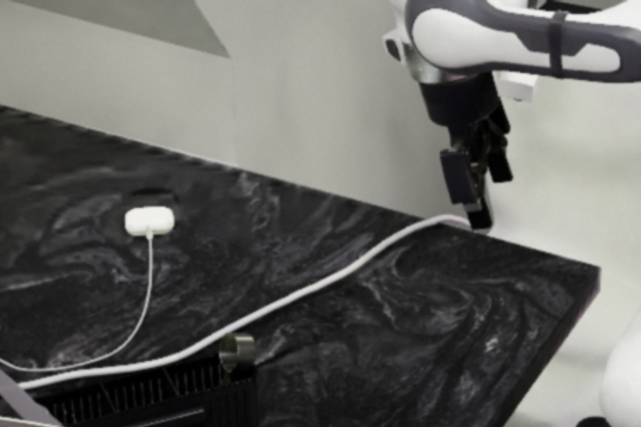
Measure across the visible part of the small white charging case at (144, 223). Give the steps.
Actual size ≈ 5.9 cm
Opposite edges: (125, 223), (173, 223)
Apparent size = 173 - 125 = 48 px
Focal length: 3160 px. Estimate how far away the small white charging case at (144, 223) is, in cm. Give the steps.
Depth = focal length × actual size / apparent size = 3160 × 5.9 / 48 = 388.4 cm
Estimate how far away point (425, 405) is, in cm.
359.0
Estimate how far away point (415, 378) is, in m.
3.629
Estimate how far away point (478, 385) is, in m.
3.618
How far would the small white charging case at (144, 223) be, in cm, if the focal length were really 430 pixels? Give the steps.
Depth = focal length × actual size / apparent size = 430 × 5.9 / 48 = 52.9 cm
